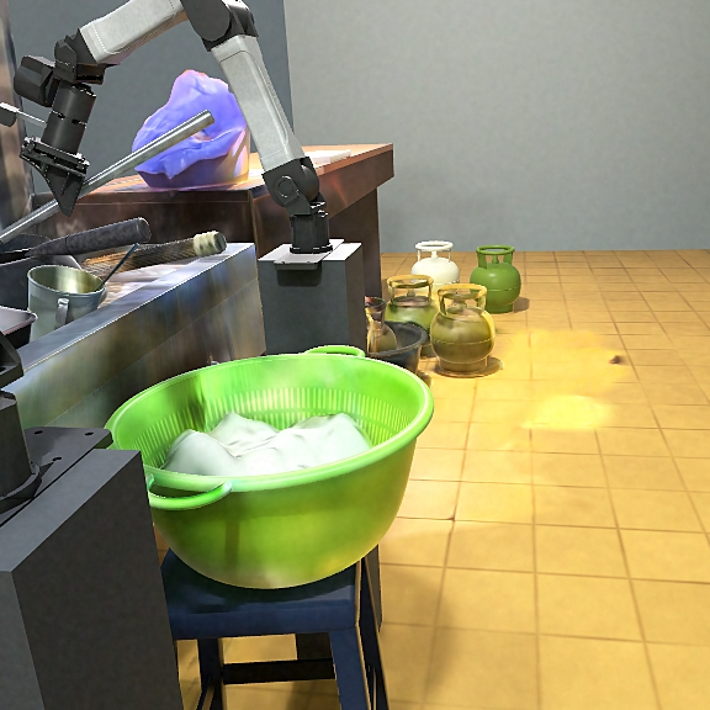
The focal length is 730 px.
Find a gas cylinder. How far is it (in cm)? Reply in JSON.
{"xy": [457, 338], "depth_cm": 279.8}
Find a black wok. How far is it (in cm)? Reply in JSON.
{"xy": [117, 234], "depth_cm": 112.3}
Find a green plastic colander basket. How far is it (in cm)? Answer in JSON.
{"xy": [329, 514], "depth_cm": 72.3}
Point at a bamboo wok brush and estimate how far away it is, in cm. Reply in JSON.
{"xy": [150, 258], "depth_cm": 137.3}
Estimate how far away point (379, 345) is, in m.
2.642
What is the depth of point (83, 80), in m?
1.174
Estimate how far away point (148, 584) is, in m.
0.519
